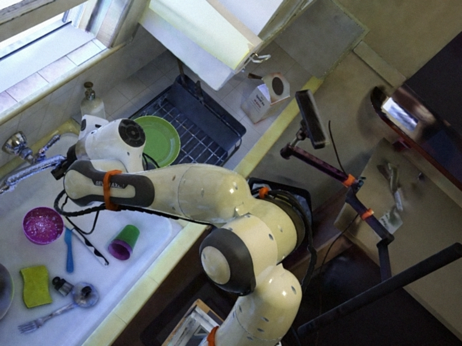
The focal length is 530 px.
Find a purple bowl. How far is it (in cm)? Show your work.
Position in the image: (37, 220)
Edge pixels: (24, 234), (61, 216)
Apparent span = √((61 - 24)² + (234 - 216)²) = 41 px
Physical span ≈ 12.3 cm
Depth = focal length × physical span / apparent span = 530 × 12.3 / 41 = 159.0 cm
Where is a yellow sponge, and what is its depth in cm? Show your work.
Position in the image: (37, 282)
Edge pixels: (32, 267), (38, 305)
Apparent span = √((38 - 32)² + (305 - 267)²) = 38 px
Physical span ≈ 11.6 cm
Depth = focal length × physical span / apparent span = 530 × 11.6 / 38 = 161.8 cm
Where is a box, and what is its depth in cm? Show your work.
Position in the image: (279, 88)
Edge pixels: (247, 98), (288, 97)
Apparent span = √((288 - 247)² + (98 - 97)²) = 41 px
Physical span ≈ 16.4 cm
Depth = focal length × physical span / apparent span = 530 × 16.4 / 41 = 212.0 cm
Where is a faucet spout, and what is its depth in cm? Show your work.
Position in the image: (11, 180)
Edge pixels: (4, 183), (62, 155)
Apparent span = √((62 - 4)² + (183 - 155)²) = 64 px
Physical span ≈ 16.1 cm
Depth = focal length × physical span / apparent span = 530 × 16.1 / 64 = 133.3 cm
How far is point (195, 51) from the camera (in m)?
1.546
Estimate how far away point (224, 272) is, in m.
0.870
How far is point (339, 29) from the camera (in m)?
2.287
